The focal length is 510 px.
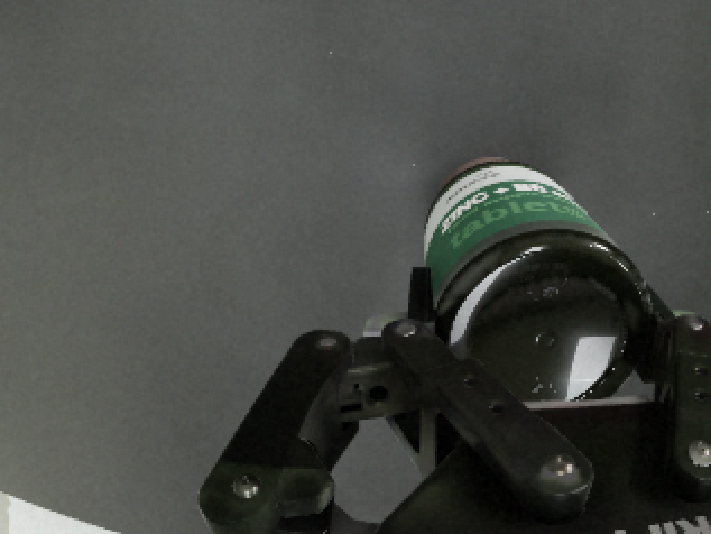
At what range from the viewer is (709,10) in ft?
0.580

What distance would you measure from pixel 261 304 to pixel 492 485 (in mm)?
207

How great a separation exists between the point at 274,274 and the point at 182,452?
16.1 centimetres

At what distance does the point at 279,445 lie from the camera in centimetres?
8.6

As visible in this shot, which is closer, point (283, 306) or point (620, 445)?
point (620, 445)

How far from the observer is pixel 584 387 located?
133 millimetres

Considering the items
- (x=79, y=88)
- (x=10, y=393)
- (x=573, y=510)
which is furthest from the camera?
(x=10, y=393)

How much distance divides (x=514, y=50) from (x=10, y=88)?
271mm

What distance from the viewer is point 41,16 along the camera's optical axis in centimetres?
21.7

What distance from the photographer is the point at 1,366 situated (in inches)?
12.71

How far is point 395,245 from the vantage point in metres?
0.246

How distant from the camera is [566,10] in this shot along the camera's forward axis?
190mm

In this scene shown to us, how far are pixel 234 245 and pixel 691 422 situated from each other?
8.80 inches

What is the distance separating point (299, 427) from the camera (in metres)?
0.090

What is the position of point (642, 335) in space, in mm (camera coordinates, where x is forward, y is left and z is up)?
(123, -78, -19)

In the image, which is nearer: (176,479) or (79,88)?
(79,88)

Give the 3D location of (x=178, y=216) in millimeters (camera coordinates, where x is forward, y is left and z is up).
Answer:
(254, 92, 26)

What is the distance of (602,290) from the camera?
0.120m

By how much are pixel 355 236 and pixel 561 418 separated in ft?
0.552

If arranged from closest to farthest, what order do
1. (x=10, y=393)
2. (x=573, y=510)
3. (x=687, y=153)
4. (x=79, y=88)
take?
(x=573, y=510), (x=687, y=153), (x=79, y=88), (x=10, y=393)

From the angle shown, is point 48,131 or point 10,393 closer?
point 48,131

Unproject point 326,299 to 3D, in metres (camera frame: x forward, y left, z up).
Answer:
(0.263, 0.015, -0.017)

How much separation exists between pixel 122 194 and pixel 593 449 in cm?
25.1
